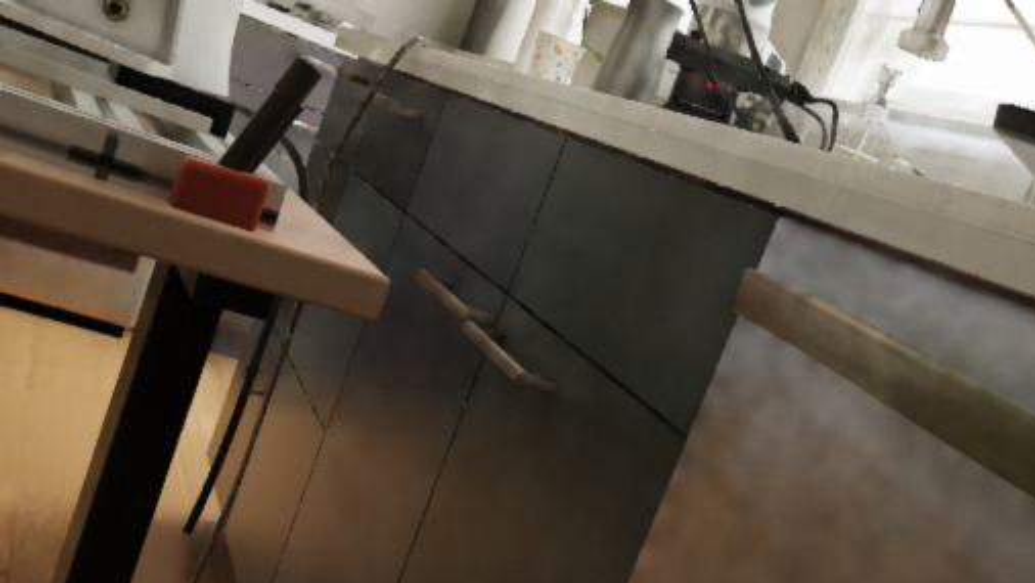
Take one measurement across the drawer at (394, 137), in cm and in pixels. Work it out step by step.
Actual size ≈ 15.1 cm
Opposite edges: (377, 187), (415, 82)
Size in the image = √((415 - 377)² + (187 - 82)²) = 112 px
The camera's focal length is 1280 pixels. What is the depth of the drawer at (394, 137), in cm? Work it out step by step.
Depth = focal length × actual size / size in the image = 1280 × 15.1 / 112 = 172.6 cm
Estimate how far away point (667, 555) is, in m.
0.794
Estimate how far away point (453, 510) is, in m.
1.173
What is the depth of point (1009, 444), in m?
0.495
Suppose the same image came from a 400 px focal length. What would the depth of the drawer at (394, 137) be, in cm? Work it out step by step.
Depth = focal length × actual size / size in the image = 400 × 15.1 / 112 = 53.9 cm
